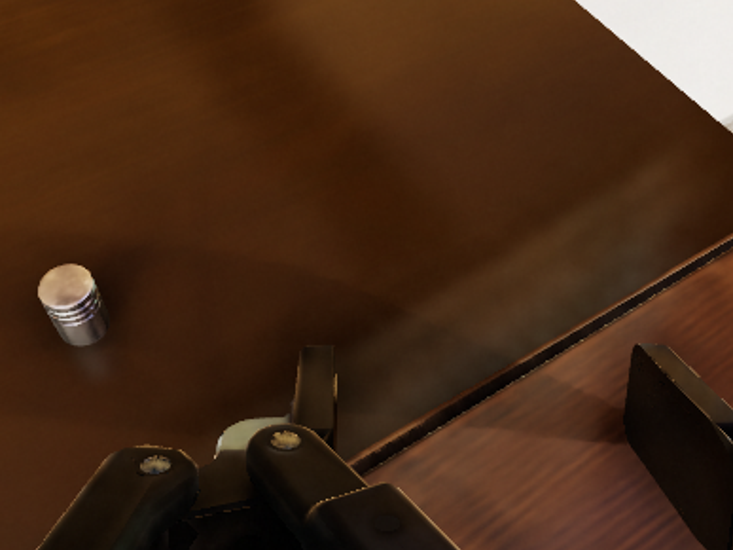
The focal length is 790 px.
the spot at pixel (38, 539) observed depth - 15.3 centimeters.
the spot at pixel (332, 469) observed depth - 11.1 centimeters.
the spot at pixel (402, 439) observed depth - 17.1 centimeters.
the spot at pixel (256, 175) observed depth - 20.5 centimeters.
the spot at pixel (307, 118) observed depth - 21.7 centimeters.
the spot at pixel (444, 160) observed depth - 21.1 centimeters.
